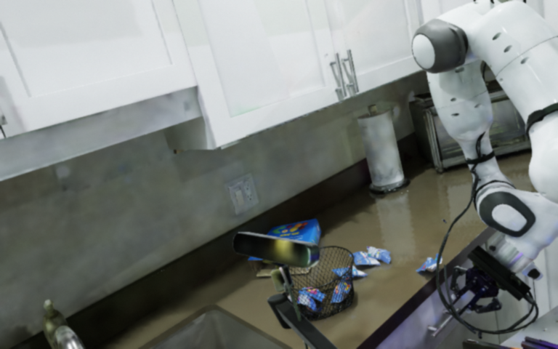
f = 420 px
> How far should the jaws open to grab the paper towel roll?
12 centimetres
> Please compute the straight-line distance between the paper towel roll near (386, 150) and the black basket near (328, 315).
81 centimetres
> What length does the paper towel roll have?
30 centimetres
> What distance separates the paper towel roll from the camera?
163 centimetres
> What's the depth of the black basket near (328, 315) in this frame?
101 centimetres
